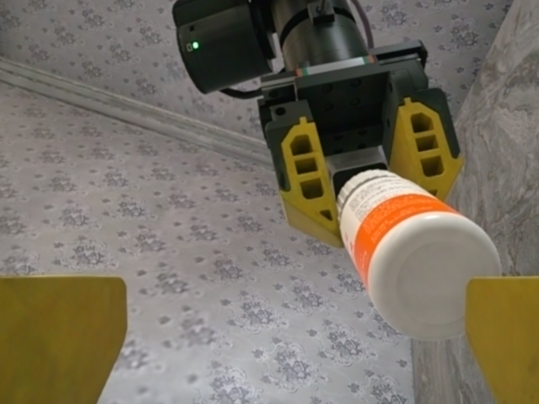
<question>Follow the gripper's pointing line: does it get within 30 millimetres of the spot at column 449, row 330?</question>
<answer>No</answer>
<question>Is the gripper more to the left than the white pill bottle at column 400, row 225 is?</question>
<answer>Yes</answer>
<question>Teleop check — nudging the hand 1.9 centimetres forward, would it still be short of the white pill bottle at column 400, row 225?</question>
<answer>Yes</answer>
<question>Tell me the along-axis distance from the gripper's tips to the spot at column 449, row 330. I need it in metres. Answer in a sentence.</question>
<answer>Ignoring sideways offset, the spot at column 449, row 330 is ahead of the fingertips along the gripper's pointing direction by 0.039 metres.</answer>
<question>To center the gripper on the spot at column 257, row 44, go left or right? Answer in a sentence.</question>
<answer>To reach the spot at column 257, row 44, the hand has to go left.</answer>
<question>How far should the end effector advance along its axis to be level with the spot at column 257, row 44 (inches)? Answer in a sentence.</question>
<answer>The fingertips would draw level with the spot at column 257, row 44 after a forward move of 8.0 inches.</answer>
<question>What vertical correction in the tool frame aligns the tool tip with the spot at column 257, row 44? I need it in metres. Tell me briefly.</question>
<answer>It's 0.095 metres up.</answer>
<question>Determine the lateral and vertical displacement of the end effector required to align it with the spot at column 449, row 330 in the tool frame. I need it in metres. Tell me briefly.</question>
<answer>Shift 0.049 metres to the right and 0.025 metres down.</answer>
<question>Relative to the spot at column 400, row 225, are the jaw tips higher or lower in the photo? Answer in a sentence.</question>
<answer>In the photo, the jaw tips appear lower than the spot at column 400, row 225.</answer>
